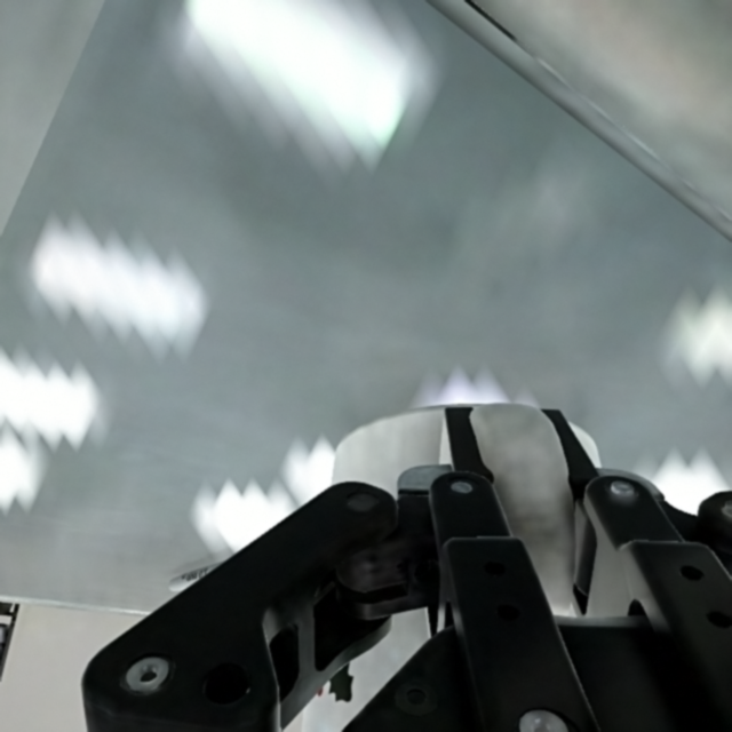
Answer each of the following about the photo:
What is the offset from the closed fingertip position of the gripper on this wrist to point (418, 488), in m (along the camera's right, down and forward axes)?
(-0.023, 0.005, -0.036)

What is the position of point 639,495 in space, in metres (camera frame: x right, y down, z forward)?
(0.049, 0.023, 0.121)

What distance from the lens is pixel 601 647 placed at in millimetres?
89

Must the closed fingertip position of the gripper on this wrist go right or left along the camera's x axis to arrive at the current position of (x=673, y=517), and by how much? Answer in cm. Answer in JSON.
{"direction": "right", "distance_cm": 2.3}

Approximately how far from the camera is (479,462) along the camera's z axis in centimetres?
13.7

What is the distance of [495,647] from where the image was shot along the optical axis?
0.260 feet

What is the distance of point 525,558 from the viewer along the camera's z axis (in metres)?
0.096

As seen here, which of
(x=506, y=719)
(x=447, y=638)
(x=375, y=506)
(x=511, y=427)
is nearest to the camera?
(x=506, y=719)

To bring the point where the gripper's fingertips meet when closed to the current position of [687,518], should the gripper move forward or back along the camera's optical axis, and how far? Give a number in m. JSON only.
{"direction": "back", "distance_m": 0.045}

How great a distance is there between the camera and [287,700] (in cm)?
10.3

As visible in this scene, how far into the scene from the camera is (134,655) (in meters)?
0.083

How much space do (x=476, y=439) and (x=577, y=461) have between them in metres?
0.021

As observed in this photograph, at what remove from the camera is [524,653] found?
0.079 m

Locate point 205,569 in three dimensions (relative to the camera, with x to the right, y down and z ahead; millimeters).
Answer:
(-102, 128, 425)

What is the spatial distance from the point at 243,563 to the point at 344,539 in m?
0.017

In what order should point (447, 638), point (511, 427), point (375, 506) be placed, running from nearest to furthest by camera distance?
point (447, 638) → point (375, 506) → point (511, 427)

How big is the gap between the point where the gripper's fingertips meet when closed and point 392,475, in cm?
3.4

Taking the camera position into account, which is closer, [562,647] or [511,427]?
[562,647]

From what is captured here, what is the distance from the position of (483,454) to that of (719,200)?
0.223 feet

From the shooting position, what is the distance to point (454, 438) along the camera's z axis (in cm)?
14.8

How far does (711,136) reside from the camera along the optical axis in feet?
0.385

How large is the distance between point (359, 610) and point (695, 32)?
107 mm

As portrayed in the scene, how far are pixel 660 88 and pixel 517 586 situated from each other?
0.081 meters

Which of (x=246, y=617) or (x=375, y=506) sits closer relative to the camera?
(x=246, y=617)

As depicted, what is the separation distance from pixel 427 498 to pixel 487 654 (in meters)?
0.052

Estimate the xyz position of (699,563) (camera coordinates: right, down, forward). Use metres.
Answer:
(0.047, 0.028, 0.095)
